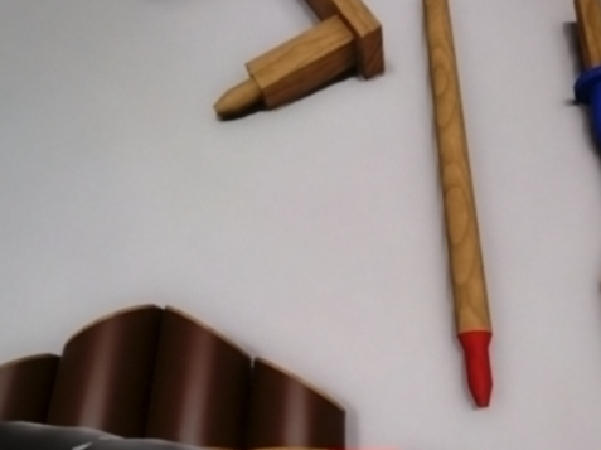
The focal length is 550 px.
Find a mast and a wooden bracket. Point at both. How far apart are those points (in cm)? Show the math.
Mast: pixel (445, 80), depth ≈ 23.0 cm
Wooden bracket: pixel (333, 40), depth ≈ 22.8 cm
Difference across the image ≈ 5.0 cm
Depth difference = 23.0 - 22.8 = 0.2 cm
Total distance = √(difference across the image² + depth difference²) = √(5.0² + 0.2²) = 5.0 cm
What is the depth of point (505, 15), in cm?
26.3
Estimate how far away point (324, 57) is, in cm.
22.8
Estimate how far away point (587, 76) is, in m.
0.222
